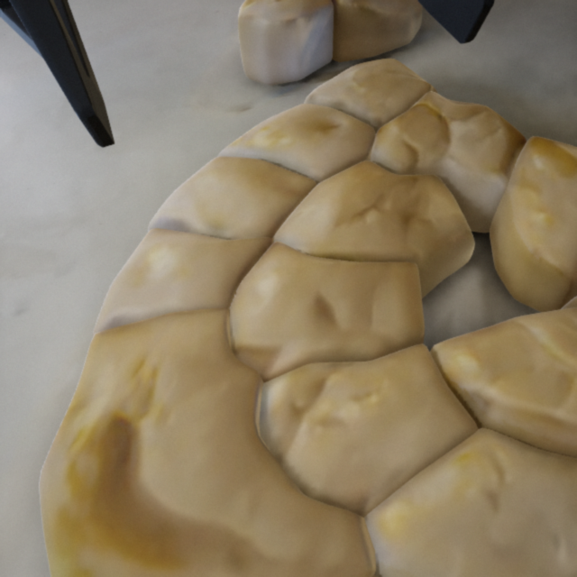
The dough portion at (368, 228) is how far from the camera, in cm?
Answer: 15.7 centimeters
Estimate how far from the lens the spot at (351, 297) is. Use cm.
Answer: 14.4 centimeters
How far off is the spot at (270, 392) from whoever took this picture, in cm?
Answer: 13.4 centimeters
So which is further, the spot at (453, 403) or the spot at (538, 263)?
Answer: the spot at (538, 263)
